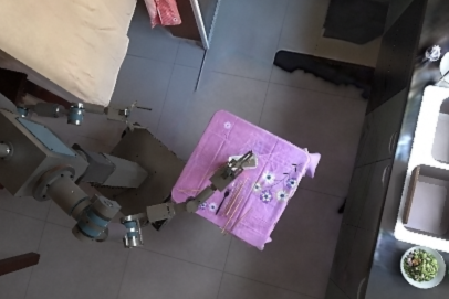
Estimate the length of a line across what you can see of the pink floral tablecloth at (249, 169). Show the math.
Actual size ≈ 61.8 cm
Opposite edges: (219, 226), (270, 132)
Size in the image = √((270 - 219)² + (226 - 132)²) = 107 px
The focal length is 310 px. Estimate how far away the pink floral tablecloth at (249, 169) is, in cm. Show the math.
Distance from the camera = focal length × actual size / size in the image = 310 × 61.8 / 107 = 179.0 cm
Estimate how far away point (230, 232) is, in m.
1.776
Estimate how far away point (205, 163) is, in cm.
182.9
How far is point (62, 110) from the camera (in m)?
1.492
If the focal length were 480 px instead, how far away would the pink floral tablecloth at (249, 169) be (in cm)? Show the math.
Distance from the camera = focal length × actual size / size in the image = 480 × 61.8 / 107 = 277.2 cm
